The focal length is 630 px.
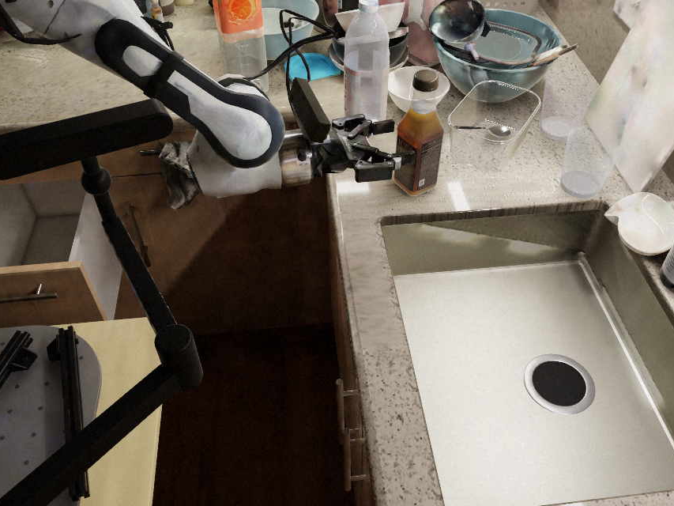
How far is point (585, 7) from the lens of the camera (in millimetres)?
1381

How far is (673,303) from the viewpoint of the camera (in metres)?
0.933

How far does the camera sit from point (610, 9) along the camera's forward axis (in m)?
1.282

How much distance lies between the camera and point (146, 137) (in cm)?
63.8

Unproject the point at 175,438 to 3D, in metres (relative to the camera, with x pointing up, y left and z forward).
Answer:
(-0.501, 0.436, 1.725)

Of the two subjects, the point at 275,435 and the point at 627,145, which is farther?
the point at 275,435

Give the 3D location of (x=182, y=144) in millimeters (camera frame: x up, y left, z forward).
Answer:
(226, 323, 1329)

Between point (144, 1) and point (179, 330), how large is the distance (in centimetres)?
116.0

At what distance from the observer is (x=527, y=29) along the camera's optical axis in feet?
4.415

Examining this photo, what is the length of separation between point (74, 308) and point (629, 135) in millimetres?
1119

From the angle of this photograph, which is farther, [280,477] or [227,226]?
[280,477]

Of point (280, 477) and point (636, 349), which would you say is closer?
point (636, 349)

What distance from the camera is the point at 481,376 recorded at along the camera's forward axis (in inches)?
40.44

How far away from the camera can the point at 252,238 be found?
158.2 centimetres

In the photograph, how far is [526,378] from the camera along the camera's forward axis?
102.3cm

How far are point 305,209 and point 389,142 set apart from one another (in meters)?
0.381

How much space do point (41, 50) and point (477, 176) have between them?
3.392 ft
